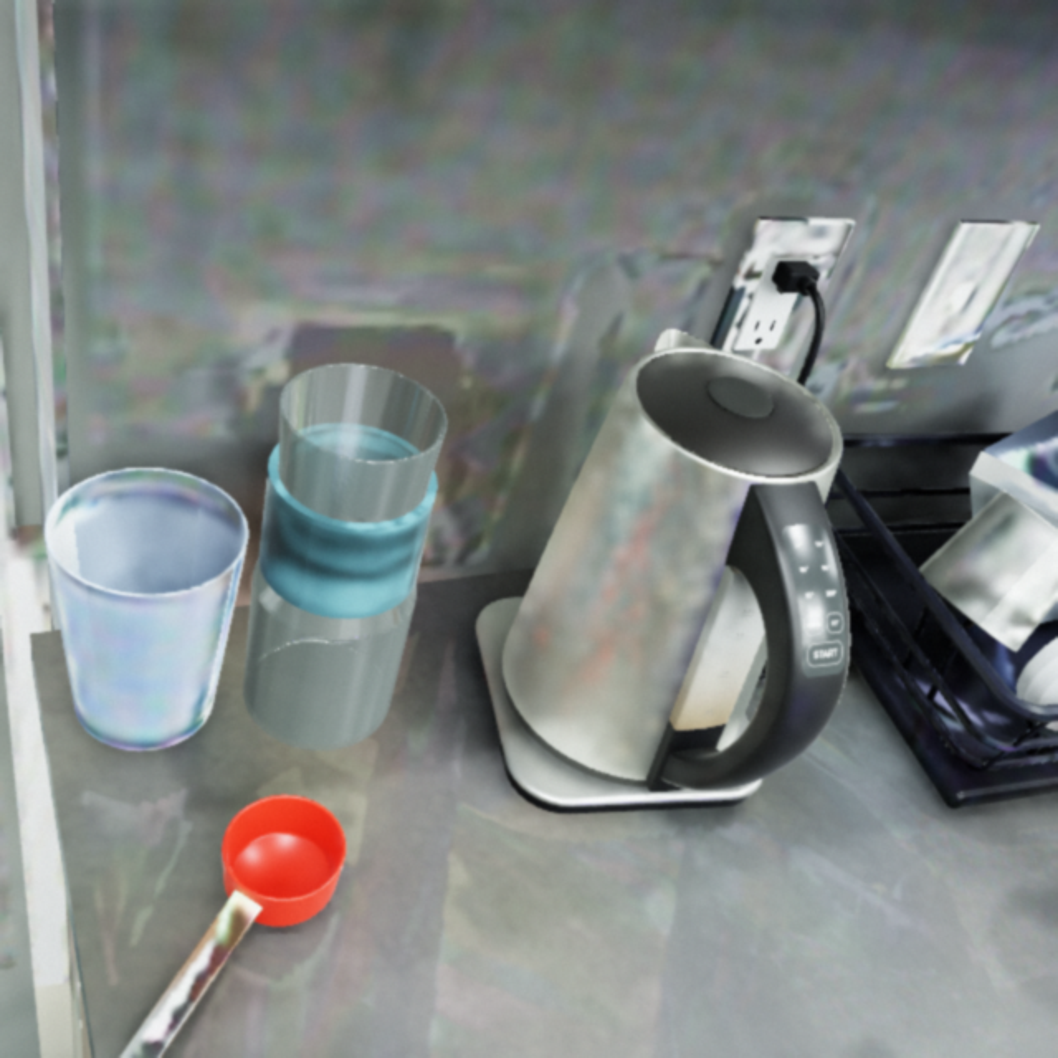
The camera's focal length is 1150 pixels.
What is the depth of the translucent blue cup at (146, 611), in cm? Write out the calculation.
Physical size ~ 15.4 cm
Opposite edges: (146, 468), (146, 750)
Size in pixels = 750 - 468 = 282 px
Depth = focal length * physical size / size in pixels = 1150 * 15.4 / 282 = 62.8 cm
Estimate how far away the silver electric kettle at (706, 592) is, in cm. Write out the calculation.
Physical size ~ 24.9 cm
Opposite edges: (621, 785), (799, 383)
Size in pixels = sqrt((799 - 621)**2 + (785 - 383)**2) = 440 px
Depth = focal length * physical size / size in pixels = 1150 * 24.9 / 440 = 65.1 cm
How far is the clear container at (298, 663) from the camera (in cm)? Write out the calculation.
Physical size ~ 22.1 cm
Opposite edges: (305, 748), (372, 365)
Size in pixels = sqrt((372 - 305)**2 + (748 - 365)**2) = 389 px
Depth = focal length * physical size / size in pixels = 1150 * 22.1 / 389 = 65.3 cm
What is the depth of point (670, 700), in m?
0.630
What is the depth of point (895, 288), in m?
0.778
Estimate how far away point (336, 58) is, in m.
0.521
